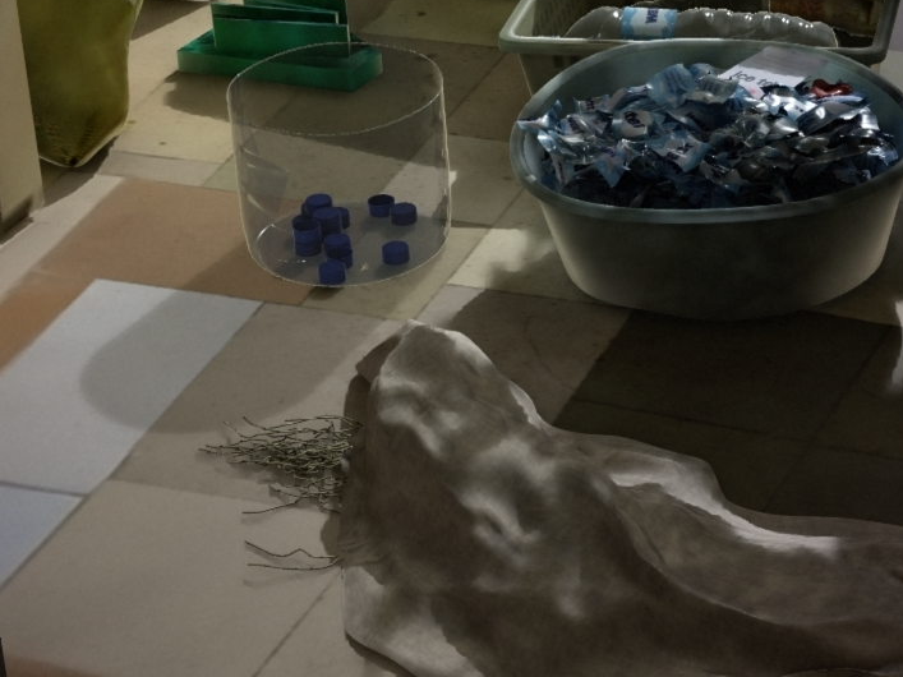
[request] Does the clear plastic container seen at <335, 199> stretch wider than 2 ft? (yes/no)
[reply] No.
